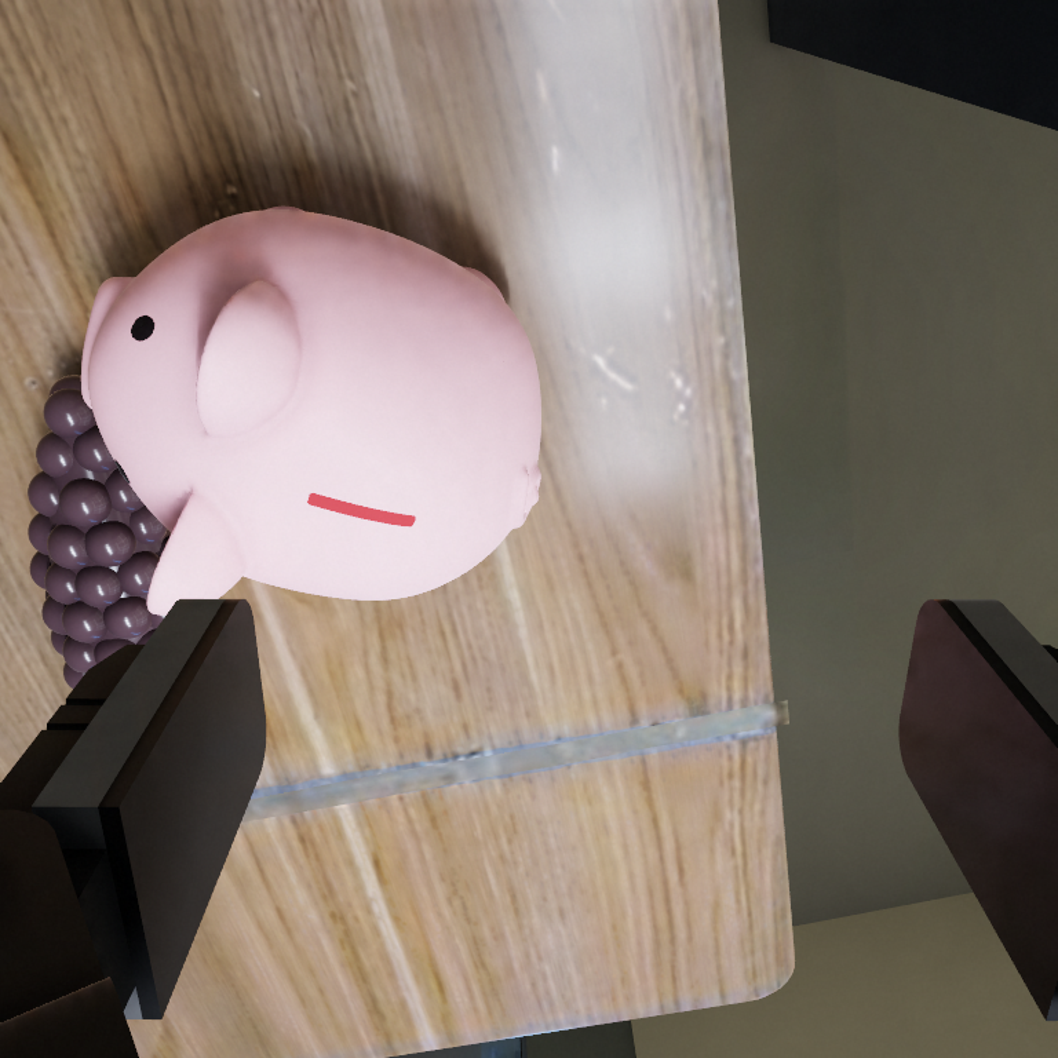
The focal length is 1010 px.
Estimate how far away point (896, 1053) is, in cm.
165.0
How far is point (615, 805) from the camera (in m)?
0.511
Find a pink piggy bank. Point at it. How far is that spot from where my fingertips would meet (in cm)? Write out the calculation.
Where the fingertips would meet: at (583, 663), depth ≈ 11.5 cm
Pink piggy bank: at (219, 364), depth ≈ 24.9 cm
Ahead = object depth - fingertip depth = 24.9 - 11.5 = 13.4 cm
Right of the fingertips ≈ -8.3 cm
Down from the fingertips ≈ -5.6 cm
Distance = √(ahead² + right² + down²) = √(13.4² + (-8.3)² + (-5.6)²) = 16.7 cm
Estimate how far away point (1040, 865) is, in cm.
8.5
